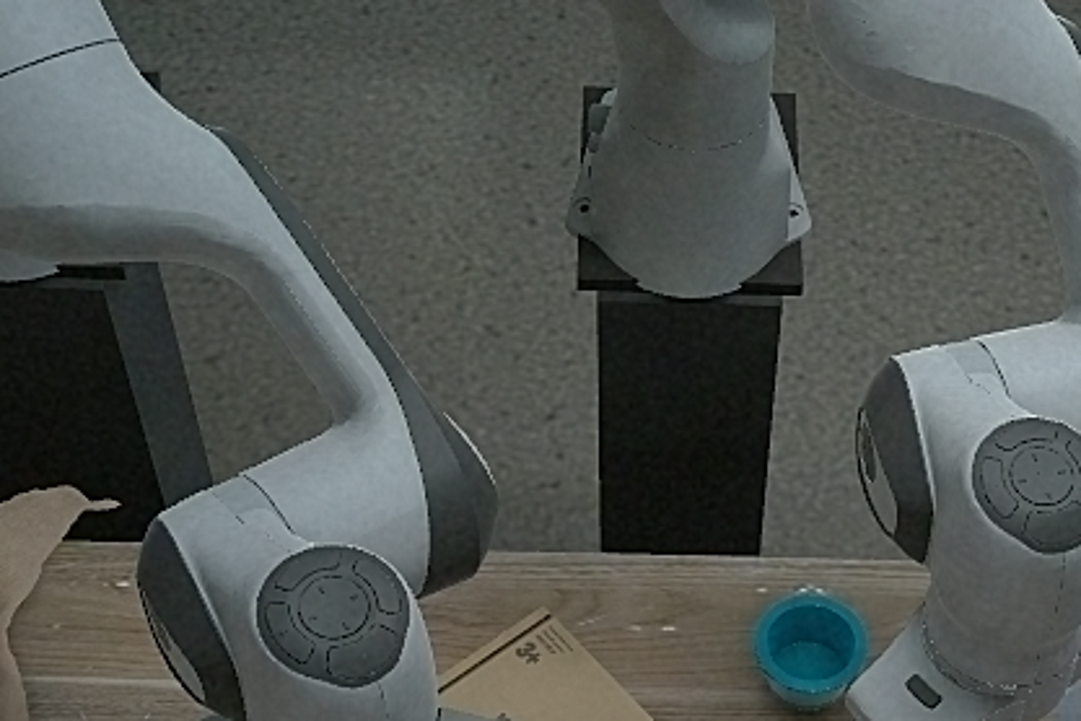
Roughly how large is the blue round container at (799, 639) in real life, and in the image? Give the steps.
Physical size ≈ 7.5 cm
Opposite edges: (772, 691), (842, 604)
Size in the image = √((842 − 772)² + (691 − 604)²) = 112 px
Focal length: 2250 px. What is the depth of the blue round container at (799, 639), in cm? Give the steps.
Distance from the camera = focal length × physical size / size in the image = 2250 × 7.5 / 112 = 150.7 cm
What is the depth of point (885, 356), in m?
2.771
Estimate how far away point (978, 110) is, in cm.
111.8
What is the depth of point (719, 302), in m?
1.705
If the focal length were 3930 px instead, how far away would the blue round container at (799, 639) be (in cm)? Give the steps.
Distance from the camera = focal length × physical size / size in the image = 3930 × 7.5 / 112 = 263.2 cm
